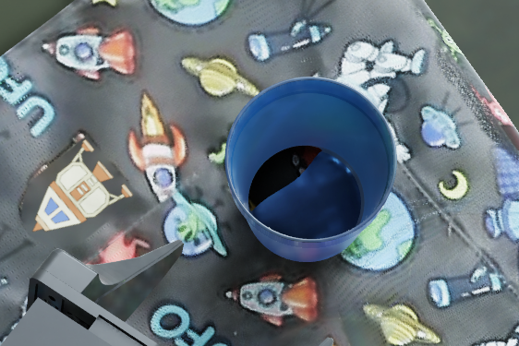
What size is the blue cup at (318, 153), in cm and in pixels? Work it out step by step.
Actual size ≈ 7.7 cm
Edge pixels: (248, 224), (371, 101)
Size in the image = √((371 − 248)² + (224 − 101)²) = 174 px
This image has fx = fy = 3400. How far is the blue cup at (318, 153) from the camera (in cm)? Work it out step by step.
Distance from the camera = focal length × actual size / size in the image = 3400 × 7.7 / 174 = 150.5 cm
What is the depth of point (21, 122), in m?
1.554
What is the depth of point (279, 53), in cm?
157.7
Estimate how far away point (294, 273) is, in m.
1.556
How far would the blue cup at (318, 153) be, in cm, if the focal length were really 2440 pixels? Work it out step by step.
Distance from the camera = focal length × actual size / size in the image = 2440 × 7.7 / 174 = 108.0 cm
